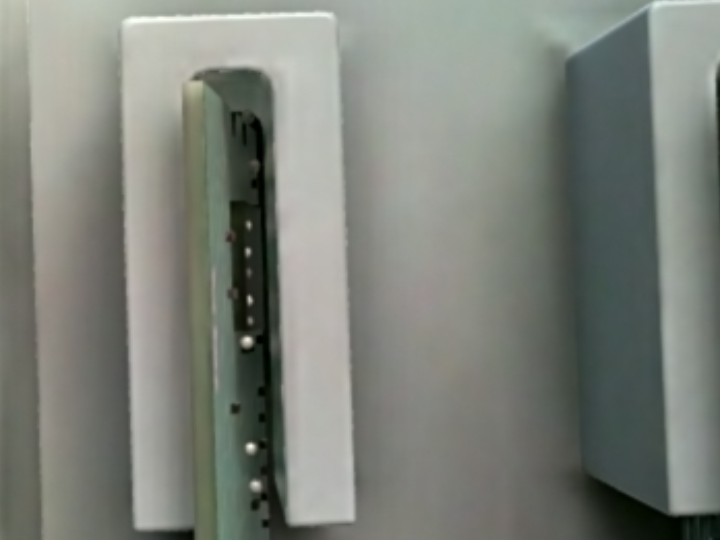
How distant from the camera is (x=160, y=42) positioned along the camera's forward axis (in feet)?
0.339

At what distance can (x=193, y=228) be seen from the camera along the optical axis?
0.098 m

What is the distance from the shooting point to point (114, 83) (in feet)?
0.416

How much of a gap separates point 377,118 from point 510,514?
3.5 centimetres

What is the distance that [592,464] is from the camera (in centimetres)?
12.6

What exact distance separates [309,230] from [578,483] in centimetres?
3.9

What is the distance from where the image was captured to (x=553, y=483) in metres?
0.130

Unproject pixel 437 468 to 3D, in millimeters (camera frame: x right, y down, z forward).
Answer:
(6, 17, 129)

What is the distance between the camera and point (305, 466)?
4.09 inches

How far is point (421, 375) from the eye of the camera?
0.129 m

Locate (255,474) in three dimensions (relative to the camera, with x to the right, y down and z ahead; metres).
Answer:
(-0.008, 0.016, 0.120)

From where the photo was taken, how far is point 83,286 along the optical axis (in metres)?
0.126

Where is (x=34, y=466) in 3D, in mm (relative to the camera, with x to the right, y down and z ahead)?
(-31, 19, 145)

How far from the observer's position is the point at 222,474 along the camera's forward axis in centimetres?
10.1
